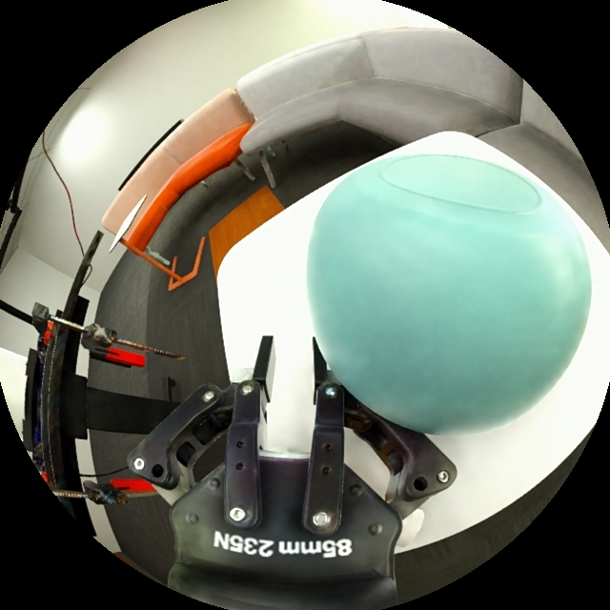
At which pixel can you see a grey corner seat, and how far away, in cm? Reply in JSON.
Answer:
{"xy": [305, 91], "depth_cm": 108.1}

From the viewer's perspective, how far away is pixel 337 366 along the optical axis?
0.276 feet

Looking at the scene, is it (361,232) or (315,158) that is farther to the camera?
(315,158)

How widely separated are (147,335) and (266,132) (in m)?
1.821

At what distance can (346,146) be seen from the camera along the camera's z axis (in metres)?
1.291

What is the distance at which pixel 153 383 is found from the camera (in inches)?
49.89

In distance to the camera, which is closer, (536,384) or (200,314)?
(536,384)

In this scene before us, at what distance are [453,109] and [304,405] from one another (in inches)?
41.35

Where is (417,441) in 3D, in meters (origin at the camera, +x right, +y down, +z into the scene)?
(0.045, 0.055, 0.066)

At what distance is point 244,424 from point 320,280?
0.063 metres

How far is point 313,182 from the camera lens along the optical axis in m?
1.258

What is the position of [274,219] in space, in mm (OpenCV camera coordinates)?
(-38, -104, 249)

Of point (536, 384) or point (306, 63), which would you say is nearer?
point (536, 384)

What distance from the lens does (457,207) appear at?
0.046m

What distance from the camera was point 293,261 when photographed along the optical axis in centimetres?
20.9

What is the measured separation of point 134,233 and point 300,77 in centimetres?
180.4

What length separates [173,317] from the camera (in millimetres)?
1398

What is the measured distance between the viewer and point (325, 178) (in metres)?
1.222

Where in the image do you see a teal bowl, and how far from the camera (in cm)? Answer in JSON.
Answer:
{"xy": [452, 325], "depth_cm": 4.2}
